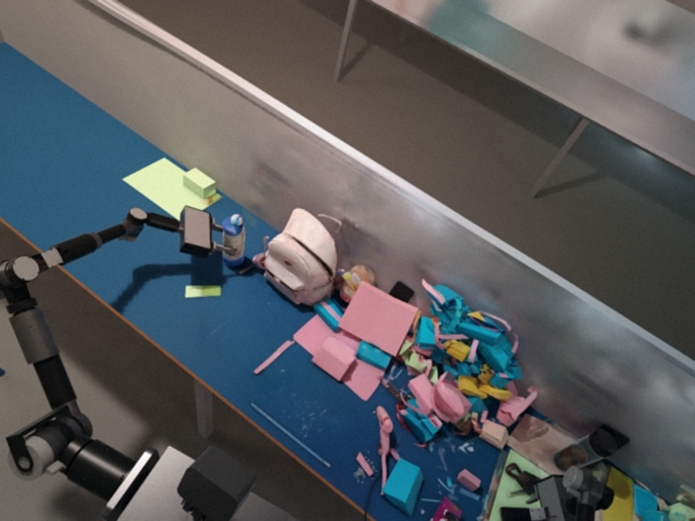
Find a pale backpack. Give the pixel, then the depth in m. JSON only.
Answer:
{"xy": [305, 239], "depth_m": 1.427}

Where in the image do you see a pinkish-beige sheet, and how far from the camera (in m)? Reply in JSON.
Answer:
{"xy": [543, 437], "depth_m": 1.472}

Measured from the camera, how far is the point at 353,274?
5.051 ft

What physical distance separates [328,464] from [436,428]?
327 millimetres

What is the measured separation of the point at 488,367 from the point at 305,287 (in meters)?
0.596

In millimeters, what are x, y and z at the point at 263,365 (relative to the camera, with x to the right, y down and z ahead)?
(-250, 314, 1416)

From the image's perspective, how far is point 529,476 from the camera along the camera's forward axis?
4.504 feet

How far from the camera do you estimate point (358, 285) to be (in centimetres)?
154.2

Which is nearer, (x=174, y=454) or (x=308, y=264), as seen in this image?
(x=174, y=454)

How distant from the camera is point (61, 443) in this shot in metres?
1.030

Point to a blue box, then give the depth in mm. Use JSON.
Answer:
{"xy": [399, 479], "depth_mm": 1267}

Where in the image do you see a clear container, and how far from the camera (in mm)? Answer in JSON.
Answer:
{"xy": [569, 458], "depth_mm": 1372}

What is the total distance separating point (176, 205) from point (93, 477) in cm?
96.6

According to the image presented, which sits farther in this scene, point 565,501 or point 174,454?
point 565,501

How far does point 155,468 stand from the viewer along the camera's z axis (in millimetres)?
989

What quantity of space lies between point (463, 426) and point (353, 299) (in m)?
0.504

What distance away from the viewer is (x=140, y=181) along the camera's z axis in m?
1.742

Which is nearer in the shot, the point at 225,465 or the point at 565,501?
the point at 225,465

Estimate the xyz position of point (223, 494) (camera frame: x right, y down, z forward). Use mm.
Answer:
(-208, 394, 798)

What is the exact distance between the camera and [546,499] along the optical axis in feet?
3.921

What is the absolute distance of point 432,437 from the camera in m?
1.386
